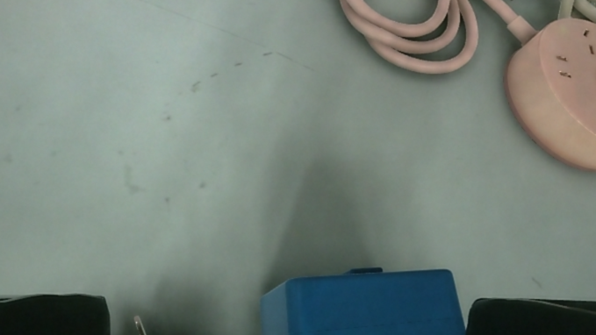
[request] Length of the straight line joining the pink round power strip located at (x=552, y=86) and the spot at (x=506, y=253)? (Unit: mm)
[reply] 103 mm
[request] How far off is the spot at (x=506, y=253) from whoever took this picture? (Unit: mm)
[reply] 211 mm
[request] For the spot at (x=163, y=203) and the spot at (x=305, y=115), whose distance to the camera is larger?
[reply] the spot at (x=305, y=115)
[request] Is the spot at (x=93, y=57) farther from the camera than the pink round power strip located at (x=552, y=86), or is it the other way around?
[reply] the pink round power strip located at (x=552, y=86)
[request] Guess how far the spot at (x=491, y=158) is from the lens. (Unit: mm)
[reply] 236 mm
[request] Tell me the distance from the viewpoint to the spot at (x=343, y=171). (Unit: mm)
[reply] 206 mm
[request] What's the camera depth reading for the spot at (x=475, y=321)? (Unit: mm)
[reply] 80 mm
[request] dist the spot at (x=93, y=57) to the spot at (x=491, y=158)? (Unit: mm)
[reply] 230 mm
